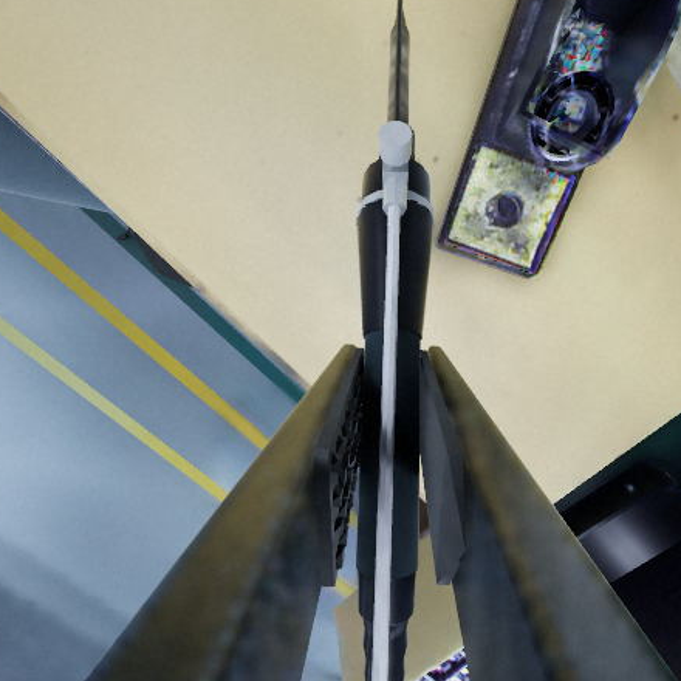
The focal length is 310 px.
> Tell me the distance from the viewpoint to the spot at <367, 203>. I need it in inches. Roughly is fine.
3
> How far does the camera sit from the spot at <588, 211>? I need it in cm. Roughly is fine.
17
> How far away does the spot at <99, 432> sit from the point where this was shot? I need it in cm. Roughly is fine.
120
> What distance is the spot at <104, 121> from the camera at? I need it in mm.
228
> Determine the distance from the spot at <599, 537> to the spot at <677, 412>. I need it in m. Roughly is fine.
0.12
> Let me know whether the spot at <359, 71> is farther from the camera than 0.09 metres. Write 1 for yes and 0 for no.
1
